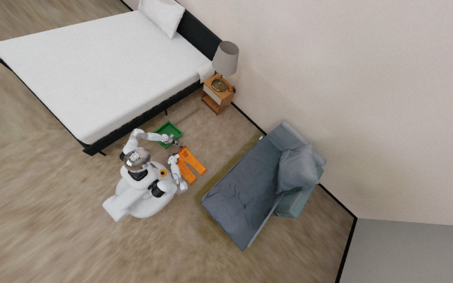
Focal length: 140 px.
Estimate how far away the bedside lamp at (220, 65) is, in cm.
178.6
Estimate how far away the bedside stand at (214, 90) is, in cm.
230.8
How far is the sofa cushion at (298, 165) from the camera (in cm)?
168.4
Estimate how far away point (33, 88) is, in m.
1.444
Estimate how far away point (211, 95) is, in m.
2.233
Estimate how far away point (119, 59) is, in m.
1.828
